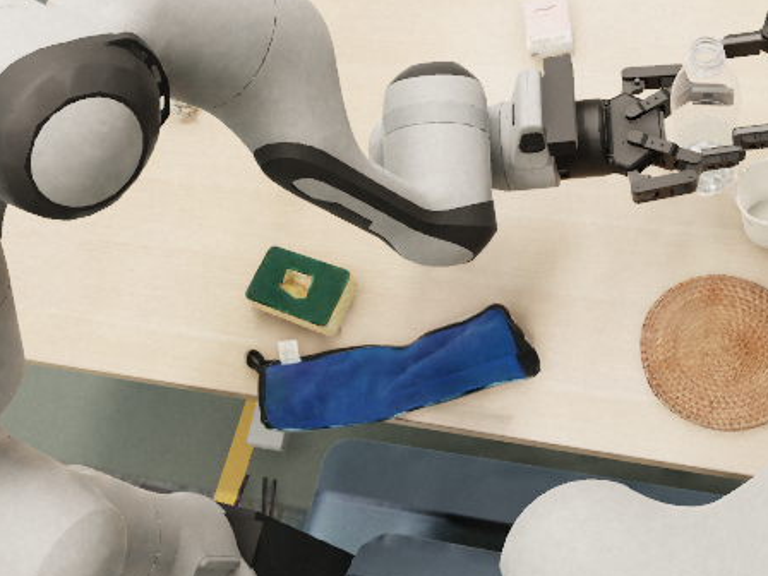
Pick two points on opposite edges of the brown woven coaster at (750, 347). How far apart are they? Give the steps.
Physical size ~ 15.7 cm
Opposite edges: (725, 274), (725, 432)
Size in pixels = 432 - 274 = 158 px
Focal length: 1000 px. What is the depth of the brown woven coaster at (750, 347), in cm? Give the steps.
Depth = focal length * physical size / size in pixels = 1000 * 15.7 / 158 = 99.4 cm
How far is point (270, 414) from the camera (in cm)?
104.6
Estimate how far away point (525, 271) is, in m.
1.069
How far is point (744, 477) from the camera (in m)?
0.928
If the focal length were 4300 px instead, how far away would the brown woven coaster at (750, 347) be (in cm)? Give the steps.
Depth = focal length * physical size / size in pixels = 4300 * 15.7 / 158 = 427.3 cm
